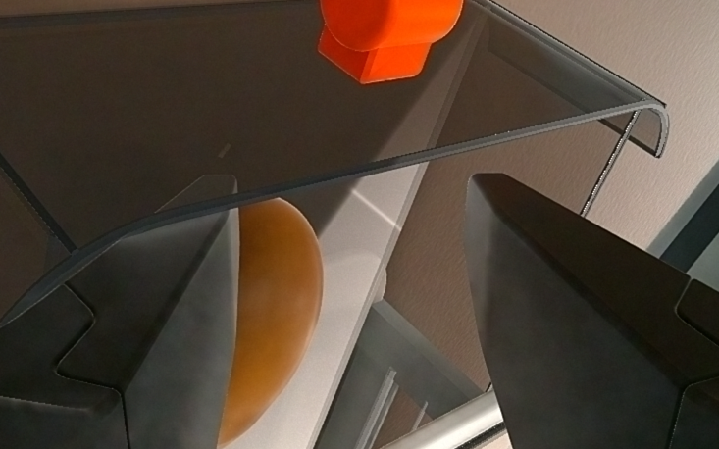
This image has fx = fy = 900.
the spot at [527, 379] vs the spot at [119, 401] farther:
spot at [527, 379]
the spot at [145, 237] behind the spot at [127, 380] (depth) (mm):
25
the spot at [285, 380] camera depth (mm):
158
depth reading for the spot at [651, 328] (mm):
70
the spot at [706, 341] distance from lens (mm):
69
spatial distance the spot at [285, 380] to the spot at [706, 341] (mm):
99
